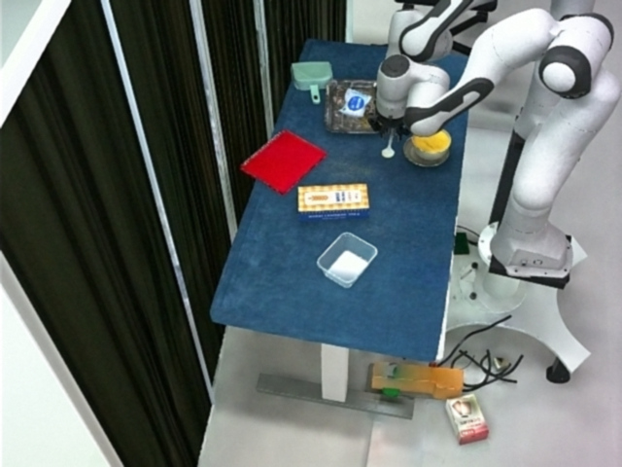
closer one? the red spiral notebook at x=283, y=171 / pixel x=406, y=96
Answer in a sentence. Weighing the red spiral notebook at x=283, y=171 against pixel x=406, y=96 for camera distance, the nearer is pixel x=406, y=96.
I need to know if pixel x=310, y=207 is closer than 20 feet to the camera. Yes
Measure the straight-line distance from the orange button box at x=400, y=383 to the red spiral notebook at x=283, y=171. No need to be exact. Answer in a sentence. The segment joining the orange button box at x=400, y=383 and the red spiral notebook at x=283, y=171 has a length of 3 feet.
